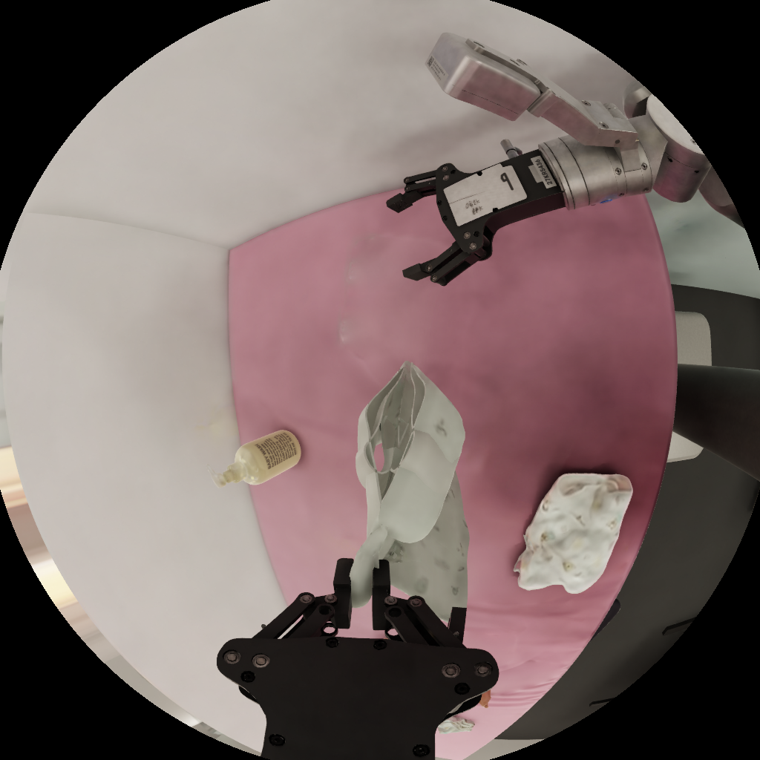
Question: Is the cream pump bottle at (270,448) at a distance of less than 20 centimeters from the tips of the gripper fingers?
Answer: No.

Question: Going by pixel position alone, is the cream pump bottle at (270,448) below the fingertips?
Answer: No.

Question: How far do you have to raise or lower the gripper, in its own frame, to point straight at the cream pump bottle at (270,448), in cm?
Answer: Down: 4.6 centimeters.

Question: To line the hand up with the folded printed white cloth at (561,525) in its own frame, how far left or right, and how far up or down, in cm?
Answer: Right: 25.8 centimeters and down: 12.0 centimeters.

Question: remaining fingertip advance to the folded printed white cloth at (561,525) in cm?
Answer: 15.5 centimeters.

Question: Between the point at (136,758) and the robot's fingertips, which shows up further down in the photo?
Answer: The point at (136,758).

